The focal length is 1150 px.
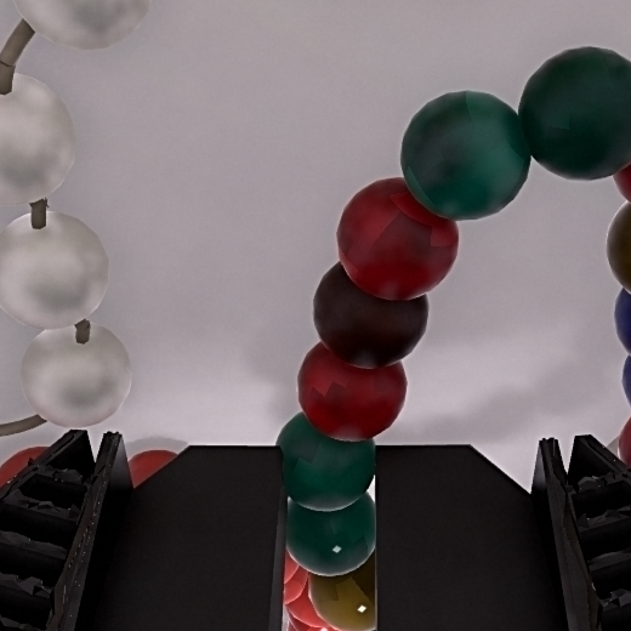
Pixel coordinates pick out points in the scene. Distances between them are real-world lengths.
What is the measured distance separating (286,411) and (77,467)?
0.041m

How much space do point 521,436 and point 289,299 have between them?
0.137ft

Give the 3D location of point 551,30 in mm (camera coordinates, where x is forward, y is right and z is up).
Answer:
(107, 22, 26)

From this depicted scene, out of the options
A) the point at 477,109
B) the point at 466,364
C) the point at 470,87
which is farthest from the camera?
the point at 466,364

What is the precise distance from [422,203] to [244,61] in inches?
0.99

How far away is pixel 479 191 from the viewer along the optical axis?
8.6cm

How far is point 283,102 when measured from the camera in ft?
0.354

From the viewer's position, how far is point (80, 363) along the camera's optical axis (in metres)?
0.115

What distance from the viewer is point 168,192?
4.44 inches

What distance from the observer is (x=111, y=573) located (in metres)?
0.096

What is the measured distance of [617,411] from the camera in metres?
0.149

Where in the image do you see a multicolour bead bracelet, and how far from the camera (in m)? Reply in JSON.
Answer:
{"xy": [358, 370], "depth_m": 0.101}

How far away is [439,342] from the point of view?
134mm

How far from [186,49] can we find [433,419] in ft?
0.199

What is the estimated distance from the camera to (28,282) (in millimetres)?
105

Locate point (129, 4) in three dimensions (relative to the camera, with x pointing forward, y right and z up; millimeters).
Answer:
(88, -14, 23)

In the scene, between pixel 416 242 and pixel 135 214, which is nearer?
pixel 416 242

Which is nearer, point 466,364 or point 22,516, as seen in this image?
point 22,516
